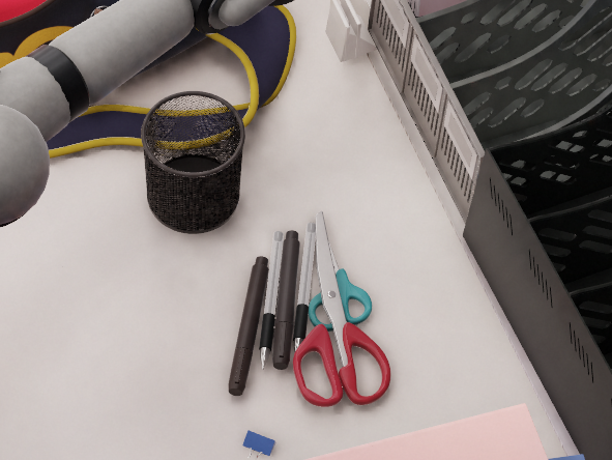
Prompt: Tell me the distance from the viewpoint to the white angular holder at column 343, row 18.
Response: Around 245 centimetres.

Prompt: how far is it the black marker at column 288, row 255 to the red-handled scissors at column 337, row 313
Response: Straight line: 7 centimetres.

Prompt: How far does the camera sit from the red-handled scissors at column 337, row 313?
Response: Maybe 233 centimetres.

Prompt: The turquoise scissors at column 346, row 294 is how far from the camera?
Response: 235 centimetres, roughly.

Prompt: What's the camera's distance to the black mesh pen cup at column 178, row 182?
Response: Roughly 231 centimetres.

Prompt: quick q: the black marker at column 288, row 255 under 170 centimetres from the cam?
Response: No.

